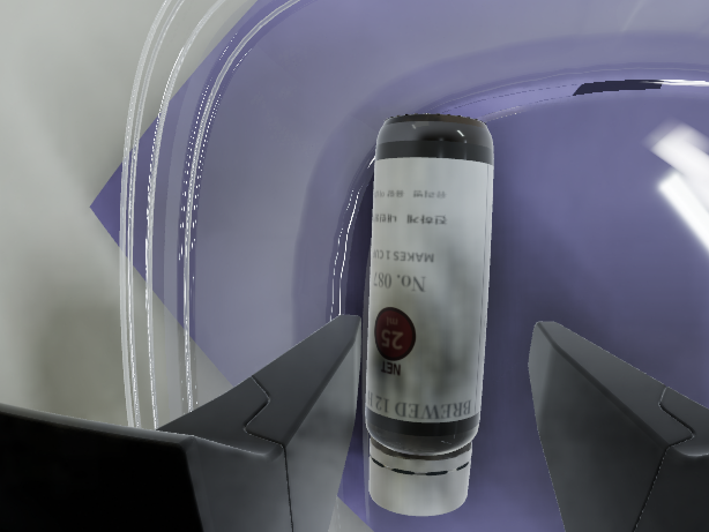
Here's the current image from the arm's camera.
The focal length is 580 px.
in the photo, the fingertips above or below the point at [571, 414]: above
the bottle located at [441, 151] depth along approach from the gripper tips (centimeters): 0.6
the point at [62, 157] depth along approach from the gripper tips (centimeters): 5.2
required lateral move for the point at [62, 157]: left
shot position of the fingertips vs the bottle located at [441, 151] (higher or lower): lower
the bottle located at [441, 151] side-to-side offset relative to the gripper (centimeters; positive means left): 0.2
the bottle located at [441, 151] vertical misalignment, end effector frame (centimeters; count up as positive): 3.7
